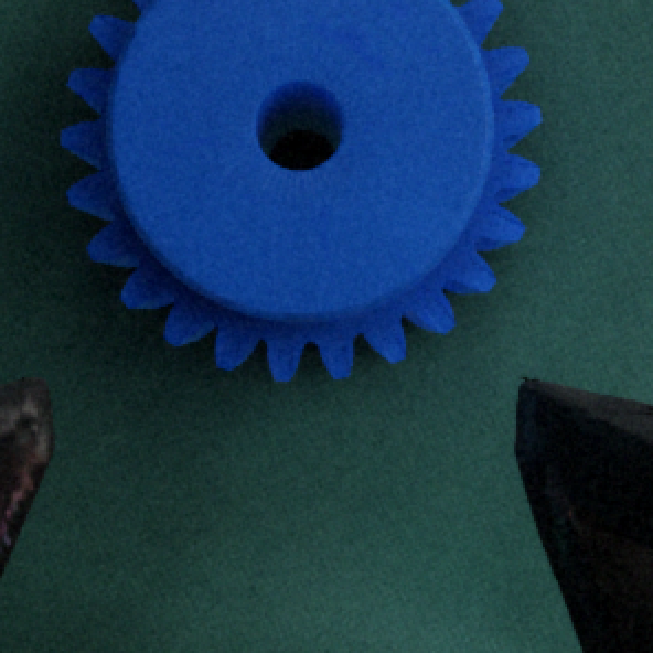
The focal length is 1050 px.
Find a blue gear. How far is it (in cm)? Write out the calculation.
Position in the image: (215, 188)
Edge pixels: (61, 146), (511, 146)
Size in pixels = 511 - 61 = 450 px
Physical size ≈ 7.5 cm
Depth = focal length × physical size / size in pixels = 1050 × 7.5 / 450 = 17.5 cm
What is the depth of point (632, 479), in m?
0.109
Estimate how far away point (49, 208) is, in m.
0.208
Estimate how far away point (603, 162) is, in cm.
20.5
